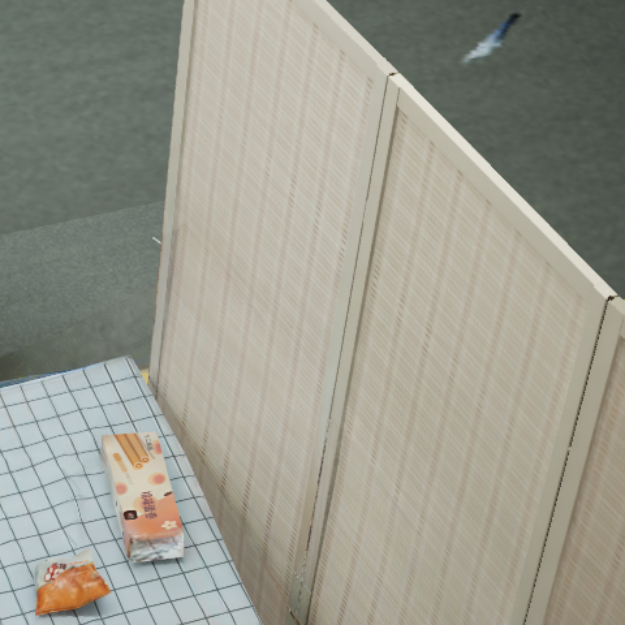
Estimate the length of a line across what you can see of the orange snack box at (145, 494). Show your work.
Real size ≈ 9.4 cm
Edges: (113, 503), (171, 488)
Apparent size = sqrt((171 - 113)^2 + (503 - 488)^2) = 60 px
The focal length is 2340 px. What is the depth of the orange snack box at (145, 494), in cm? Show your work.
Distance from the camera = focal length * real size / apparent size = 2340 * 9.4 / 60 = 366.6 cm
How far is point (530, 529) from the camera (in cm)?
299.3
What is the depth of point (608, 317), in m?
2.686
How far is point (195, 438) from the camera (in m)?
3.839
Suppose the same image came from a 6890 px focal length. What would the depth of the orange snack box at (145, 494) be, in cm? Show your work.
Distance from the camera = focal length * real size / apparent size = 6890 * 9.4 / 60 = 1079.4 cm
